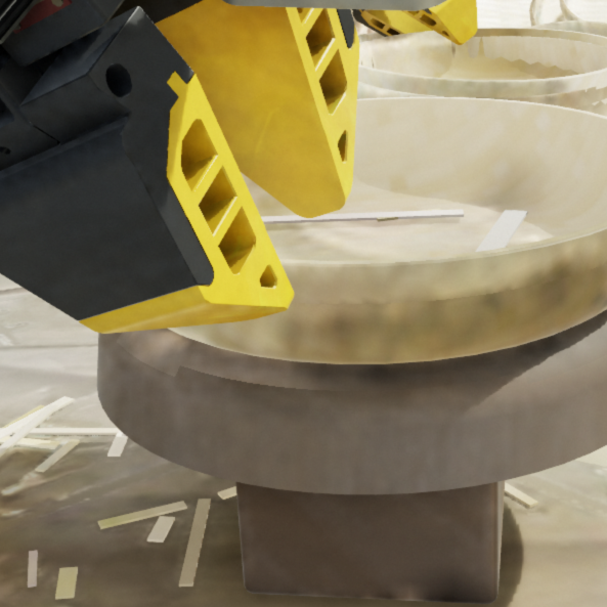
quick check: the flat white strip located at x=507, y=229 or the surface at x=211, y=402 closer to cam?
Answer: The surface at x=211, y=402.
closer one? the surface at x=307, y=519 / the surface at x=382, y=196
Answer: The surface at x=307, y=519.
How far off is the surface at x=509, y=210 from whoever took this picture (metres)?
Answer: 0.408 meters.
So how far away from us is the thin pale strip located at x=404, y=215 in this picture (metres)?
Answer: 0.409 meters.
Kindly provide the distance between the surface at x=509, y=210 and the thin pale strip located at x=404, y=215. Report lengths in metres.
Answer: 0.031 meters.
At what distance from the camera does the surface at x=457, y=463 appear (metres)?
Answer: 0.316 meters.
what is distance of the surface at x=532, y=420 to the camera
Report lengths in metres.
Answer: 0.319 meters.
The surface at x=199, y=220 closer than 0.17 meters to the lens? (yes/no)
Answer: No.
